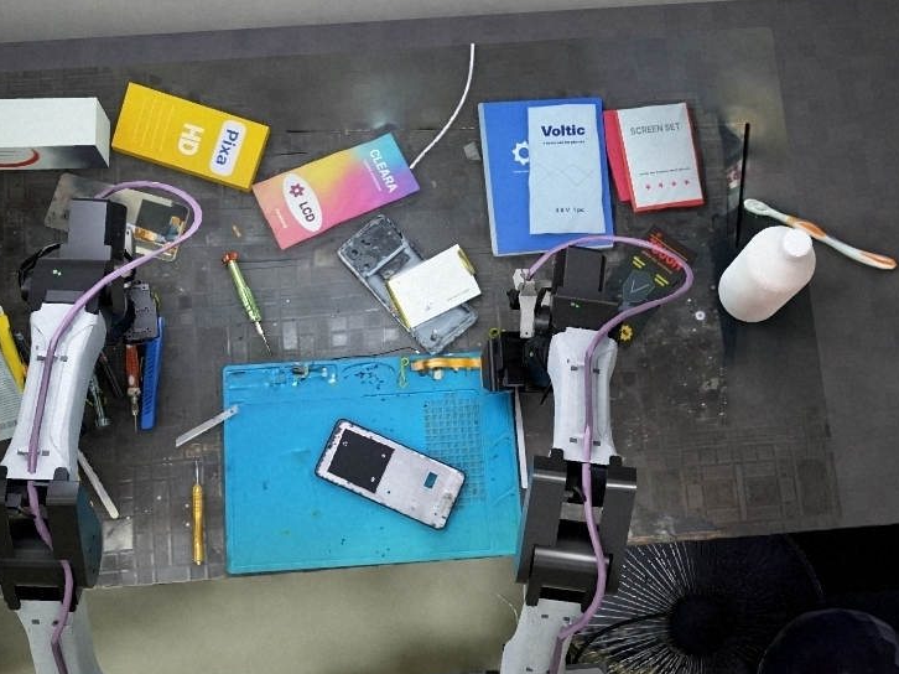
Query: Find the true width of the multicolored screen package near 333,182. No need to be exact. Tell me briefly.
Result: Approximately 9 cm.
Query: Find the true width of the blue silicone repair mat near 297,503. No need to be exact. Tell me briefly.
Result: Approximately 24 cm.
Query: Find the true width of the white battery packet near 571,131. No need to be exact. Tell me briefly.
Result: Approximately 9 cm.
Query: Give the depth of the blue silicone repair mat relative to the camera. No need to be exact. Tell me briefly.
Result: Around 155 cm.
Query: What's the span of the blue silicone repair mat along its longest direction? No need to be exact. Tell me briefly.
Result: It's 34 cm long.
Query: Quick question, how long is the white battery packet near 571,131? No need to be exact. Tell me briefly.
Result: It measures roughly 17 cm.
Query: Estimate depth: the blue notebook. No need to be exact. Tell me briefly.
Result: It's about 164 cm away.
